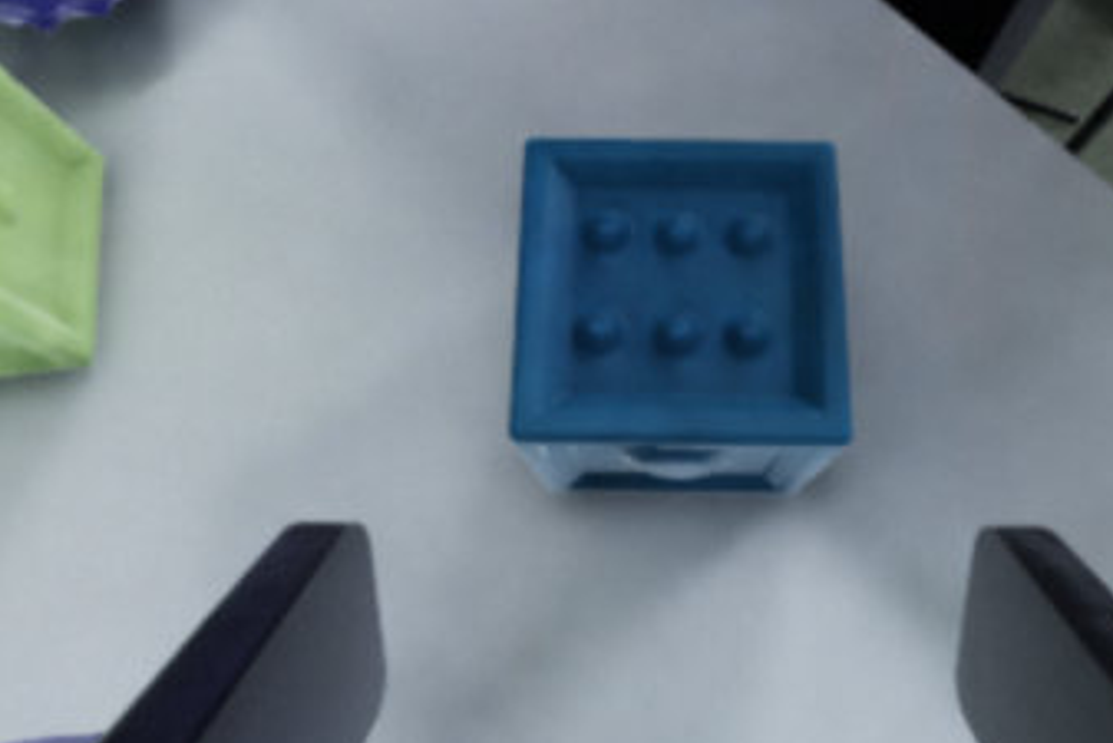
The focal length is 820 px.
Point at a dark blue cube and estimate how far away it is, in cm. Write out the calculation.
Pixel: (678, 272)
Edge pixels: (516, 317), (845, 317)
Span in the image = 845 − 516 = 329 px
Actual span ≈ 5.3 cm
Distance from the camera = focal length × actual span / span in the image = 820 × 5.3 / 329 = 13.2 cm
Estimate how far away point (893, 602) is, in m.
0.173
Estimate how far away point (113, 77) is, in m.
0.207
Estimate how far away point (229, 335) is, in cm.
18.9
